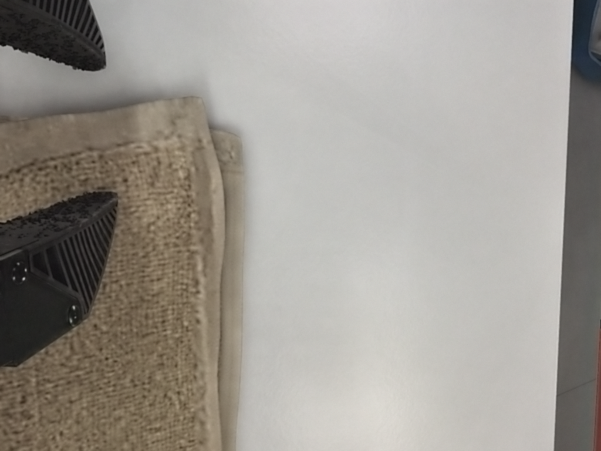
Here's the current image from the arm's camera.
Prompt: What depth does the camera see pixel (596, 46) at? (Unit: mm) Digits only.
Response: 1633

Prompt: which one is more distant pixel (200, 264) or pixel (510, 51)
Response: pixel (510, 51)

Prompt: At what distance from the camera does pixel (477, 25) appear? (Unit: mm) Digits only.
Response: 327

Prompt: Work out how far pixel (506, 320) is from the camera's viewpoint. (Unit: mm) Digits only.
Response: 377

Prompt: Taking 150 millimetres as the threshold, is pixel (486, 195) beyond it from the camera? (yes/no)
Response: yes

